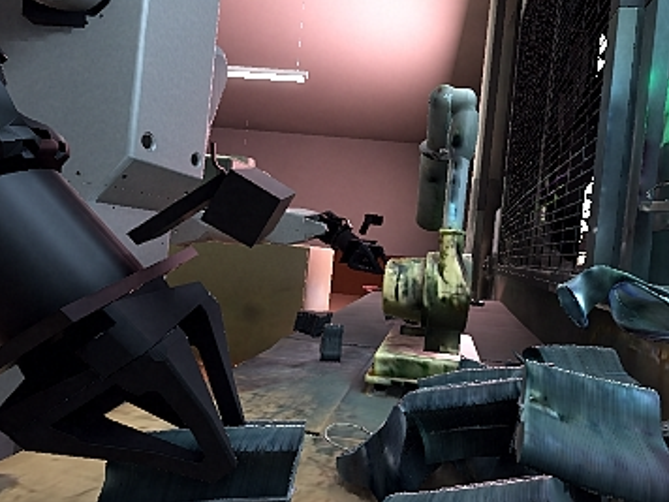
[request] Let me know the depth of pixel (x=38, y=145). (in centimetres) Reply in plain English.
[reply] Pixel (x=38, y=145) has a depth from the camera of 19 cm.
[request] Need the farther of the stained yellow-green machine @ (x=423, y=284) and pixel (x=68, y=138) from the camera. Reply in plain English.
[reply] Looking at the stained yellow-green machine @ (x=423, y=284) and pixel (x=68, y=138), the one further back is pixel (x=68, y=138).
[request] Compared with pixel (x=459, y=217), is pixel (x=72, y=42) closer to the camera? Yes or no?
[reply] no
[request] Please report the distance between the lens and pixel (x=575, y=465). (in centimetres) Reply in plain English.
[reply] The range from the camera to pixel (x=575, y=465) is 17 cm.
